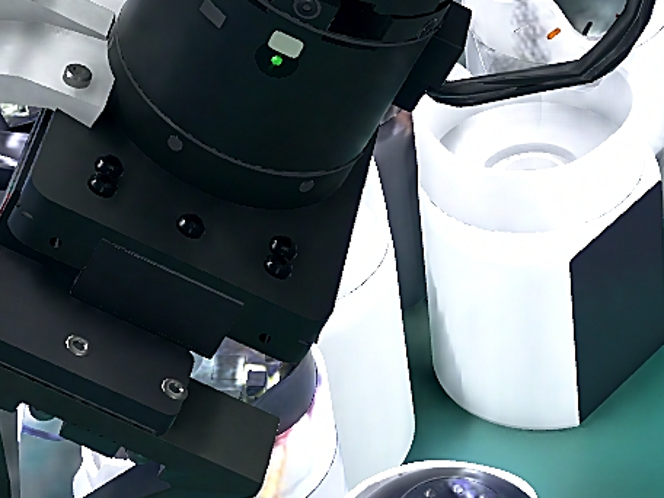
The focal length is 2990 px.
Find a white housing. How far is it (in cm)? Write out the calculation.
Location: (577, 319)
Edges: (425, 261), (663, 241)
Span in pixels = sqrt((663 - 425)**2 + (261 - 241)**2) = 239 px
Real span ~ 9.1 cm
Distance = focal length * real span / span in pixels = 2990 * 9.1 / 239 = 113.8 cm
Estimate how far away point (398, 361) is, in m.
1.097
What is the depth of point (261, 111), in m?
0.582
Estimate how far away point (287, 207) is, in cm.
60.3
